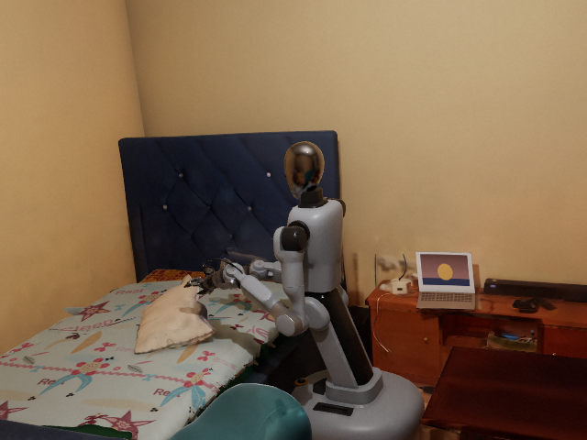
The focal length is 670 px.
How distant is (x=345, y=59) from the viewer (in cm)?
365.7

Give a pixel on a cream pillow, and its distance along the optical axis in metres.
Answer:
(161, 323), 3.124 metres

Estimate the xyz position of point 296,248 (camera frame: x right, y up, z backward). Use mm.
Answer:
(13, -115, -2686)

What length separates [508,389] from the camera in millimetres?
2586

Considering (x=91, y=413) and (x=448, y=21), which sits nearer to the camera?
(x=91, y=413)

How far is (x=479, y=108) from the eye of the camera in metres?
3.402

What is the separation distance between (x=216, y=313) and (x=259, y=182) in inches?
32.92

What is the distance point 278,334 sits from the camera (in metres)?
3.272

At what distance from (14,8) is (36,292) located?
1.525 metres

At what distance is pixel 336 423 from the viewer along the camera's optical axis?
9.321ft

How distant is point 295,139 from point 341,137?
0.280 m

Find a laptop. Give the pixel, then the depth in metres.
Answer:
(456, 267), 3.537 metres

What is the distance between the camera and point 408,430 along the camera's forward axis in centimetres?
284.3

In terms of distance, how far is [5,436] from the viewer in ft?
7.740

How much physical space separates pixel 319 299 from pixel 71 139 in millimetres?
1887

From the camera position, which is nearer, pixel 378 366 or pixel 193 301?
pixel 193 301

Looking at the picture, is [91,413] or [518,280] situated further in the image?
[518,280]

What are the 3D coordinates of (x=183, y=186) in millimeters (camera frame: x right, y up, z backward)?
(-666, 204, -4087)

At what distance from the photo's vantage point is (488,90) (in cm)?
335.8

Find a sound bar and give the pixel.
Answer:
(555, 294)
